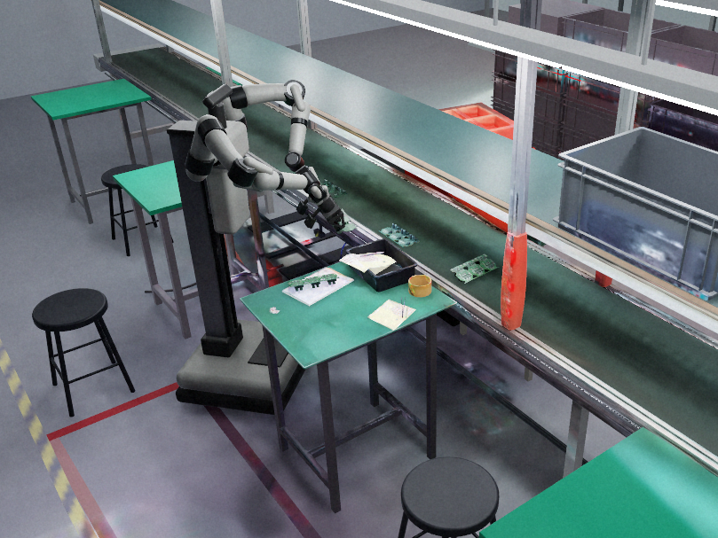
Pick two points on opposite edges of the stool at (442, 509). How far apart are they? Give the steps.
True size ≈ 28.2 cm
Edges: (402, 509), (497, 509)
Size in pixels = 497 − 402 = 95 px
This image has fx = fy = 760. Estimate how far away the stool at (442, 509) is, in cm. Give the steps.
Depth = focal length × true size ÷ size in pixels = 760 × 28.2 ÷ 95 = 225.6 cm
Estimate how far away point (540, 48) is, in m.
1.739
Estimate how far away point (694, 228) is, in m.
1.861
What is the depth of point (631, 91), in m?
2.363
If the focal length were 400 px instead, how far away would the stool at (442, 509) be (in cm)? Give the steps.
Depth = focal length × true size ÷ size in pixels = 400 × 28.2 ÷ 95 = 118.7 cm
